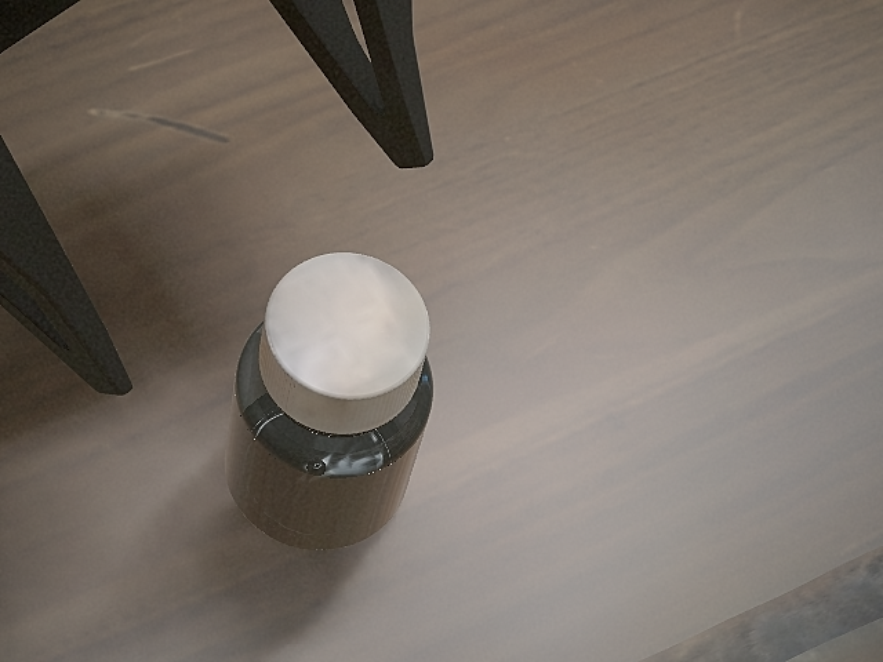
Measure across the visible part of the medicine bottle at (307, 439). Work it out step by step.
Actual span ~ 4.5 cm
Opposite edges: (229, 421), (413, 464)
Span in pixels = sqrt((413 - 229)**2 + (464 - 421)**2) = 189 px
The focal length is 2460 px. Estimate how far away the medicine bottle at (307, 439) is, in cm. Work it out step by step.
Depth = focal length * actual span / span in pixels = 2460 * 4.5 / 189 = 58.6 cm
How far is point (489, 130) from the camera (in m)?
0.672
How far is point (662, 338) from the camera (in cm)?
64.9
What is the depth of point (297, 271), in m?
0.551
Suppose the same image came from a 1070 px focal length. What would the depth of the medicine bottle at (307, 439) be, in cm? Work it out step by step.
Depth = focal length * actual span / span in pixels = 1070 * 4.5 / 189 = 25.5 cm
